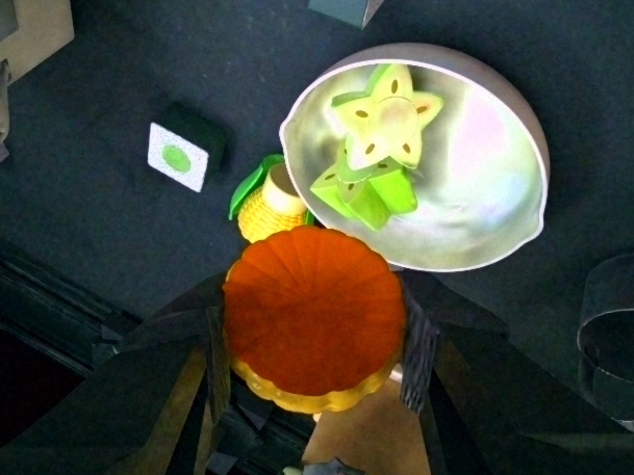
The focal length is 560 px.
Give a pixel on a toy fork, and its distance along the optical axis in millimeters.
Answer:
[1,120], 251 millimeters

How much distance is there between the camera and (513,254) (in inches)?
11.63

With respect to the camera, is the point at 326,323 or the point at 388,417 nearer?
the point at 326,323

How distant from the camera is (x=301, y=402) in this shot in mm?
104

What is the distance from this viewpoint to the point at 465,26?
223 mm

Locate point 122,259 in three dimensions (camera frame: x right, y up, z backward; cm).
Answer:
(-16.9, -1.9, -48.1)

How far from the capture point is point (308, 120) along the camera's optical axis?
26.8cm

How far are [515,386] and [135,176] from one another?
0.348 meters

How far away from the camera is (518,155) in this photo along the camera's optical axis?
0.247m

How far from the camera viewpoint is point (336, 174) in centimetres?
26.6

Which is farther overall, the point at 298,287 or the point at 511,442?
the point at 298,287

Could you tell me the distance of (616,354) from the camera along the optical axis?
0.933ft

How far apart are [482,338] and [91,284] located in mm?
517

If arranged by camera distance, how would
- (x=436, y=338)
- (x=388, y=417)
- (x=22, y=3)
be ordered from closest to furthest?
1. (x=436, y=338)
2. (x=22, y=3)
3. (x=388, y=417)

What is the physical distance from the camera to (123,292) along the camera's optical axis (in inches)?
20.79

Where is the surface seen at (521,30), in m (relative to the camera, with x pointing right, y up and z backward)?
(0.077, 0.078, -0.216)

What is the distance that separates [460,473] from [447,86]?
18.2cm

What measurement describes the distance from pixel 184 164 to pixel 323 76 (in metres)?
0.122
